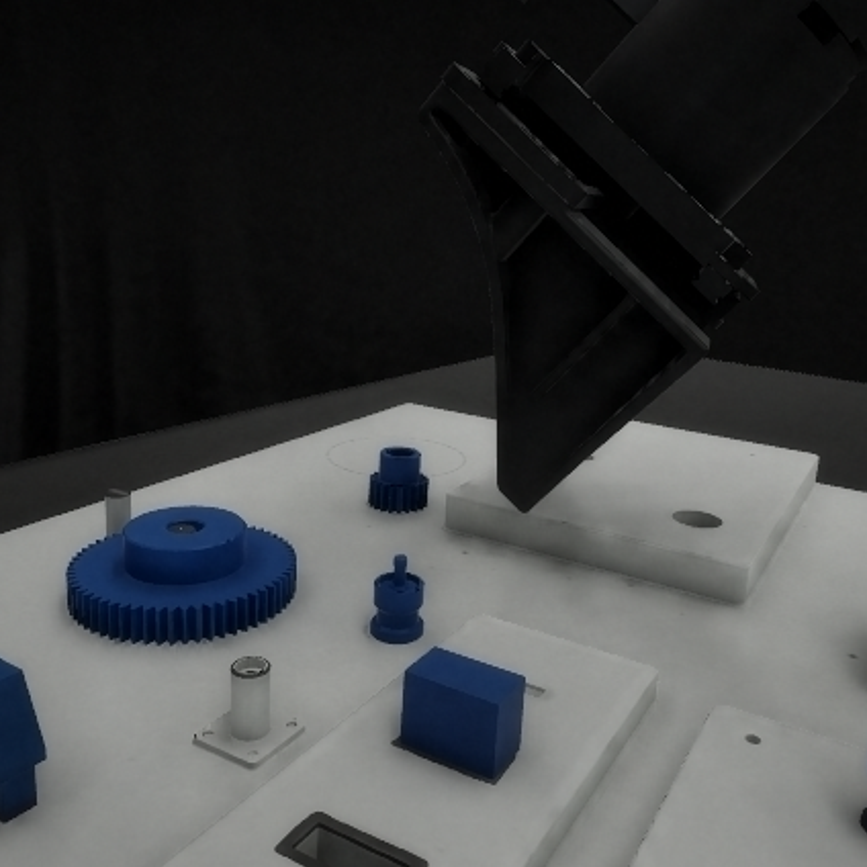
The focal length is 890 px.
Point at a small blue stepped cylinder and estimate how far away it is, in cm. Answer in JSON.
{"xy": [391, 624], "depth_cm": 23.6}
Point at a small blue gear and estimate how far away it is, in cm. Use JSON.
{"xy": [397, 471], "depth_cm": 33.0}
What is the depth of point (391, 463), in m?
0.329
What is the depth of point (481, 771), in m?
0.171
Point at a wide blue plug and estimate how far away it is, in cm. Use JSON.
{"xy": [446, 686], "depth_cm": 17.2}
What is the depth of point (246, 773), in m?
0.181
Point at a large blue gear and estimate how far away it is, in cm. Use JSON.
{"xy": [225, 577], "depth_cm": 24.6}
